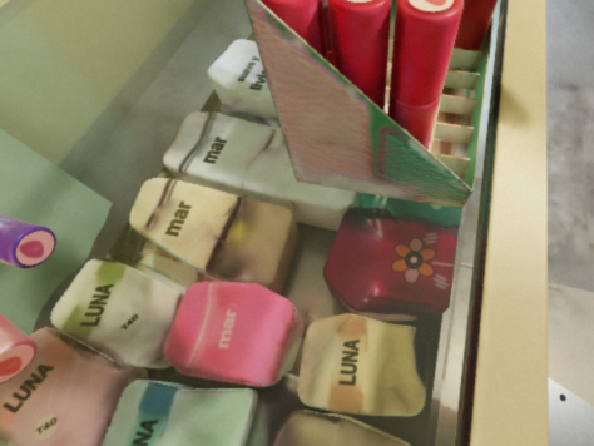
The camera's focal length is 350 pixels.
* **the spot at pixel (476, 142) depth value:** 13.4 cm
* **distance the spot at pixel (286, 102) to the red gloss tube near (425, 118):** 4.7 cm
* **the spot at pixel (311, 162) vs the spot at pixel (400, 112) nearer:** The spot at pixel (400, 112)
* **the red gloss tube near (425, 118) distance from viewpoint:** 10.4 cm
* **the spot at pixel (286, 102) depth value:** 11.5 cm
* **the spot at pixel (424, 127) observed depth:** 10.8 cm
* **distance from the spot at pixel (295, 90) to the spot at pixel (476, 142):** 8.2 cm
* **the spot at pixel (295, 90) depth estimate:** 10.9 cm
